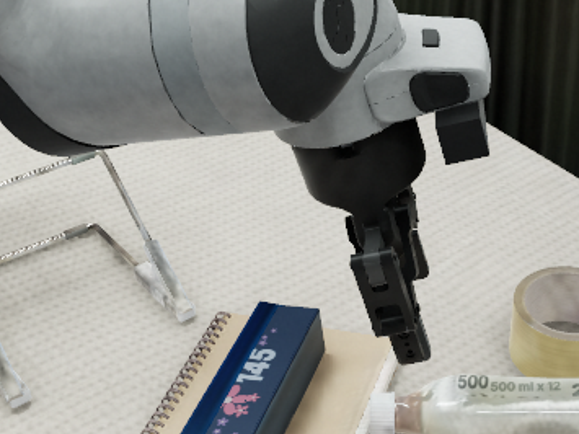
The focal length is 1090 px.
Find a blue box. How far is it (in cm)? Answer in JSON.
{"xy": [243, 402], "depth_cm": 74.3}
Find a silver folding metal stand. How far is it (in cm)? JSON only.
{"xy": [159, 279], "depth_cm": 90.6}
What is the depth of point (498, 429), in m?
0.756
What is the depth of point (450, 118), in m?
0.593
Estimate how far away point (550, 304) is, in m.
0.891
